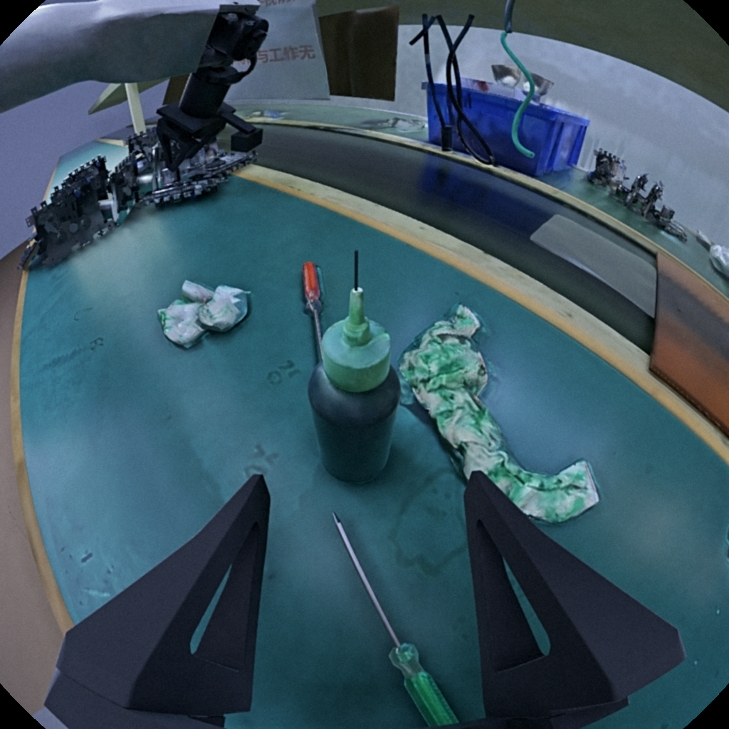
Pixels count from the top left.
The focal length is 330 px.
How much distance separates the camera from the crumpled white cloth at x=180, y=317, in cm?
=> 22.0
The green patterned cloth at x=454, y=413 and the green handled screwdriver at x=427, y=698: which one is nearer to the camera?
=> green handled screwdriver
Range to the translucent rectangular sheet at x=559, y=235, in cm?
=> 35.5
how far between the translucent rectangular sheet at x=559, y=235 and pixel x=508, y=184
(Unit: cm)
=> 20.0
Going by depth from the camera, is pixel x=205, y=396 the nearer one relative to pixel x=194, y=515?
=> No
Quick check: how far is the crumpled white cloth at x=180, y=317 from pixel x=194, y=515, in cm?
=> 14.5
